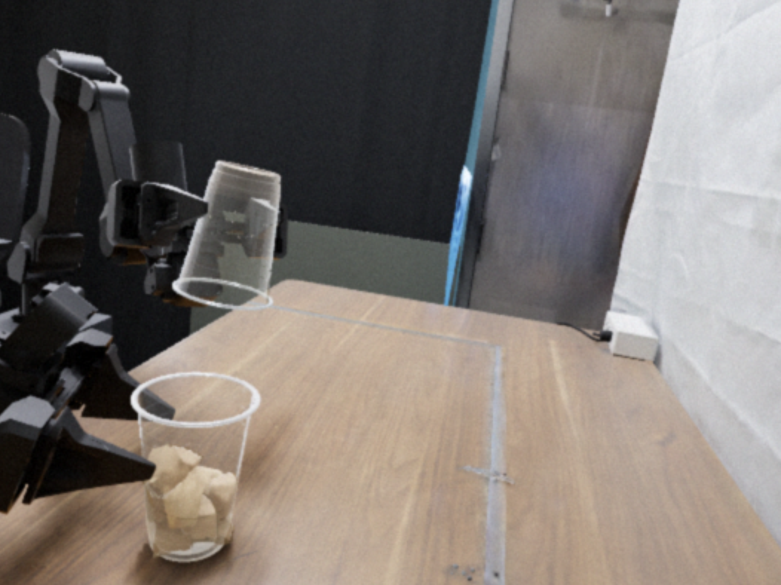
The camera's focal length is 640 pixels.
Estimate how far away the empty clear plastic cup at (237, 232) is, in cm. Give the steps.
Physical span ~ 12.7 cm
Edges: (219, 307), (254, 168)
Span in pixels = sqrt((254 - 219)**2 + (307 - 168)**2) = 143 px
Distance = focal length * physical span / span in pixels = 640 * 12.7 / 143 = 56.8 cm
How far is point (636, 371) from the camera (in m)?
1.055
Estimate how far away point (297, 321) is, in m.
1.111
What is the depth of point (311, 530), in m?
0.544
